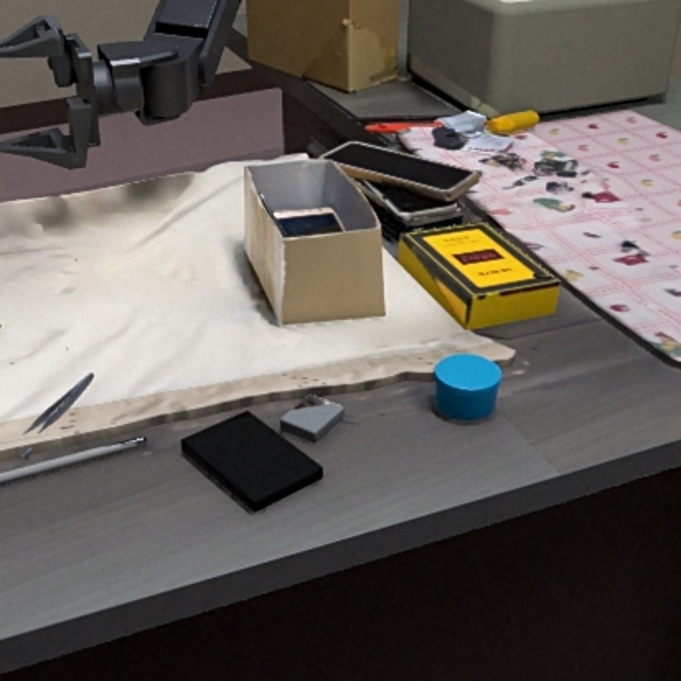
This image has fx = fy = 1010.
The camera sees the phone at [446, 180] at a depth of 3.8 ft.
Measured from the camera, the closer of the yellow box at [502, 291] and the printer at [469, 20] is the yellow box.
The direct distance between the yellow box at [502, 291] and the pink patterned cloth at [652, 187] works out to 1.3 ft.
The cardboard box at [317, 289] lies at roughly 3.1 ft from the camera.
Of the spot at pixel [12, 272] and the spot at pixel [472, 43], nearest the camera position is the spot at pixel [12, 272].
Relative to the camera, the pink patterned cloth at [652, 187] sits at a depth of 4.2 ft.
